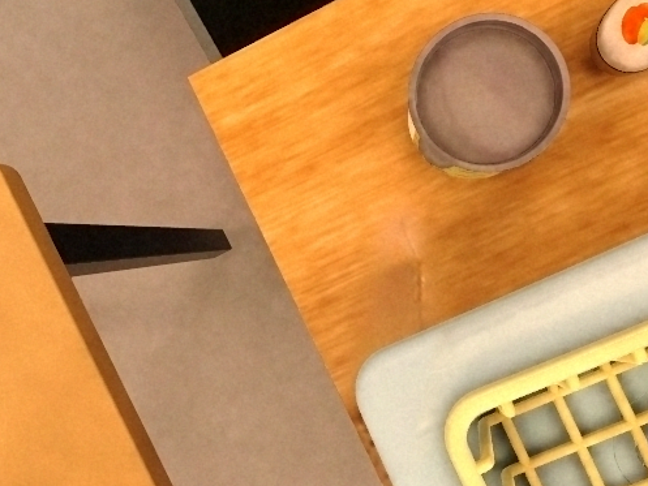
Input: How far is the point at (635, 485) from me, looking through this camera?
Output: 30.0 cm.
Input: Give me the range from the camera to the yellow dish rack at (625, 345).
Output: 24.5 cm.
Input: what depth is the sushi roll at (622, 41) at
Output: 30.2 cm.
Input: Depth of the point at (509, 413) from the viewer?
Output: 25.2 cm.
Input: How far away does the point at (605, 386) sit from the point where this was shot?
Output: 30.6 cm.
